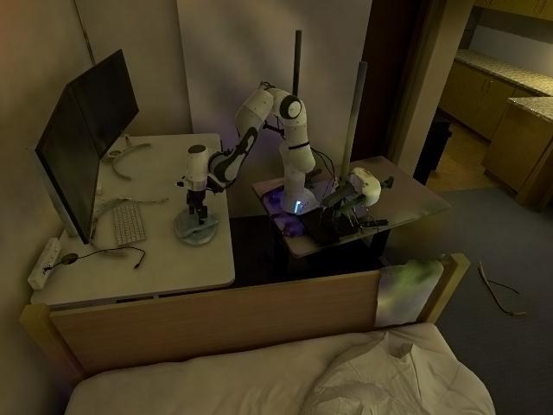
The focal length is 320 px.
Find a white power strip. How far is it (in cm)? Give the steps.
Position in the image: (54, 248)
Opposite edges: (32, 289), (57, 239)
Span in the image = sqrt((57 - 32)^2 + (289 - 239)^2) = 56 px
Actual span: about 22.1 cm
Distance from the camera = focal length * actual span / span in the image = 320 * 22.1 / 56 = 126.3 cm
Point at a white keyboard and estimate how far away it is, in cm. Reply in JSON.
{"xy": [126, 216], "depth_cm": 152.2}
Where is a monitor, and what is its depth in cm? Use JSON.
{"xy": [97, 105], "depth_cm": 154.9}
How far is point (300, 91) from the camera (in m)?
2.383
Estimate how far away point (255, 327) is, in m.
1.305
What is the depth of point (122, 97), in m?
1.814
